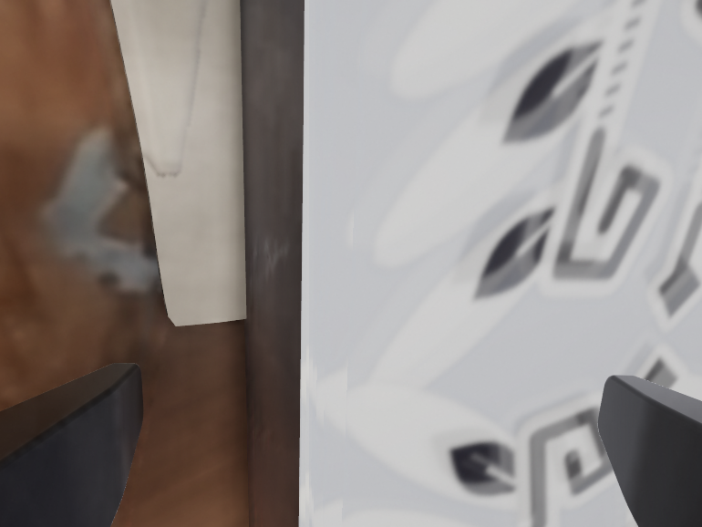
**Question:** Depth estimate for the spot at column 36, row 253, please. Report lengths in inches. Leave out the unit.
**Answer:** 5.3

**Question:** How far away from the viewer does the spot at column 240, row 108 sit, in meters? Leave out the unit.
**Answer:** 0.140

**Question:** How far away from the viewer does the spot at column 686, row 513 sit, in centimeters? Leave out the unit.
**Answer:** 9.1

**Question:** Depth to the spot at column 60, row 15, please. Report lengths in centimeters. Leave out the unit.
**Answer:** 12.4

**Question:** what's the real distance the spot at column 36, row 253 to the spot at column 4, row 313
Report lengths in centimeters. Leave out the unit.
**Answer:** 1.3

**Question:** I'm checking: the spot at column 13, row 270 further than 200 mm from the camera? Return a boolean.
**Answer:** False

